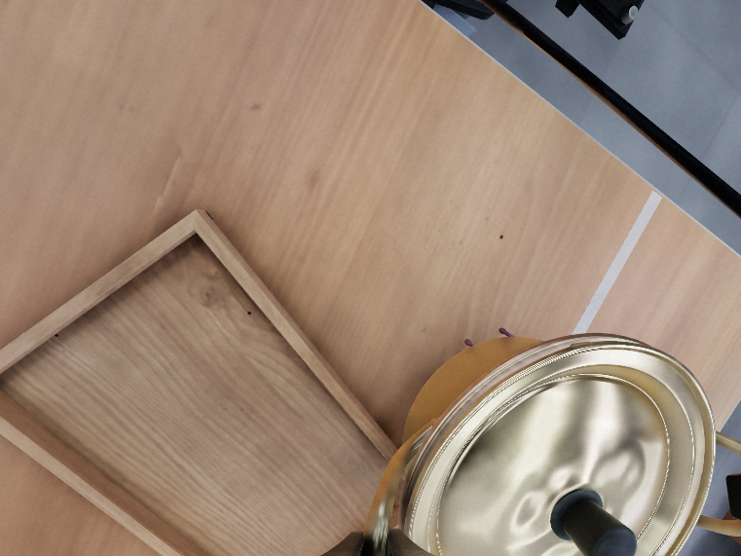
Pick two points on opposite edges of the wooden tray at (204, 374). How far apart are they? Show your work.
Physical size ≈ 16.1 cm
Edge pixels: (96, 505), (306, 336)
Size in pixels = √((306 - 96)² + (505 - 336)²) = 270 px
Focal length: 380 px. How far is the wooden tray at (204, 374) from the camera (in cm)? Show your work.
Depth = focal length × physical size / size in pixels = 380 × 16.1 / 270 = 22.7 cm
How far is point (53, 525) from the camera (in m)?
0.249
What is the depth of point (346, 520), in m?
0.291
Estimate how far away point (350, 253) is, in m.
0.250
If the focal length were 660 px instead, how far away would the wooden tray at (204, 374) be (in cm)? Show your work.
Depth = focal length × physical size / size in pixels = 660 × 16.1 / 270 = 39.4 cm
